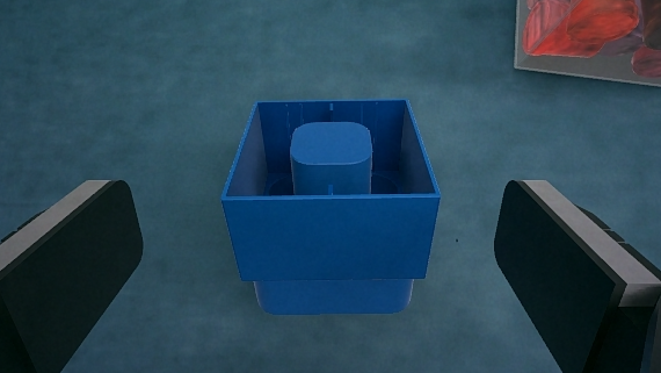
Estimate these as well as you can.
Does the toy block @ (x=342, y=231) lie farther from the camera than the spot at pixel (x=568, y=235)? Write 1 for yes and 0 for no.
1
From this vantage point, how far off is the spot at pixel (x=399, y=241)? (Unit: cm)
About 12.2 cm
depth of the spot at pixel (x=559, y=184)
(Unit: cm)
About 20.3 cm
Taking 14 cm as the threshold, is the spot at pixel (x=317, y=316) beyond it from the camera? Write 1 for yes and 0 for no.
1
